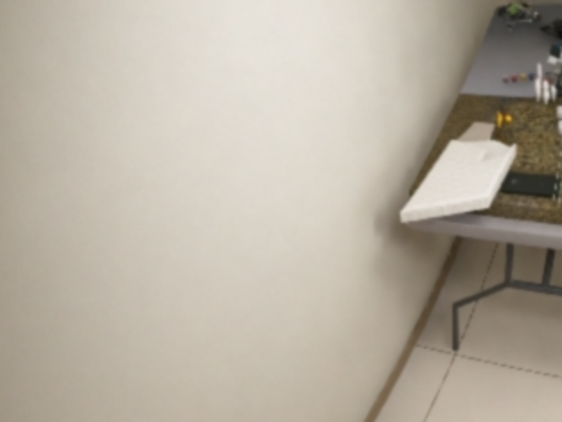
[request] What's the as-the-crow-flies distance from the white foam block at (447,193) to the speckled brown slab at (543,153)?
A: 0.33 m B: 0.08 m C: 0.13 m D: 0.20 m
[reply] A
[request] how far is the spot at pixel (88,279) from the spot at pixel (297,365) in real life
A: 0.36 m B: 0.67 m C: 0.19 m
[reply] B
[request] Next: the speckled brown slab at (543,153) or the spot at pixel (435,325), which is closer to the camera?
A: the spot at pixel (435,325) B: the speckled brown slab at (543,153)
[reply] B
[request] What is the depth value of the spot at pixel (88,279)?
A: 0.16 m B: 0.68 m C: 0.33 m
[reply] B
